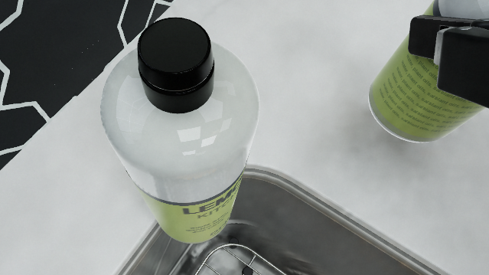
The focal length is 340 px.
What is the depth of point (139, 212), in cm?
27.6
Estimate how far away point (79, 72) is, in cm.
30.9
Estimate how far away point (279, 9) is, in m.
0.38
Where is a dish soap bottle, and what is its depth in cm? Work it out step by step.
Position in the image: (177, 185)
Endpoints: (126, 171), (258, 92)
Size in pixels = sqrt((258 - 126)^2 + (171 - 92)^2) = 154 px
Actual size: about 5.8 cm
Distance = focal length * actual size / size in pixels = 340 * 5.8 / 154 = 12.8 cm
